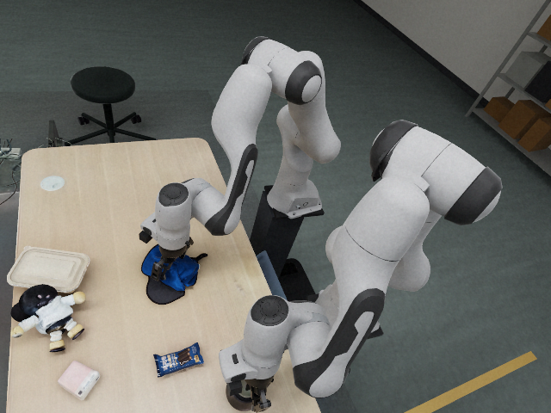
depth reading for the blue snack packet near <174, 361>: 904 millimeters
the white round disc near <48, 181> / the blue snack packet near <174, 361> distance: 790 millimeters
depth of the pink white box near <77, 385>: 828 millimeters
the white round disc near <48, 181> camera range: 1232 millimeters
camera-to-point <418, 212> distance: 522 millimeters
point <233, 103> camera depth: 795 millimeters
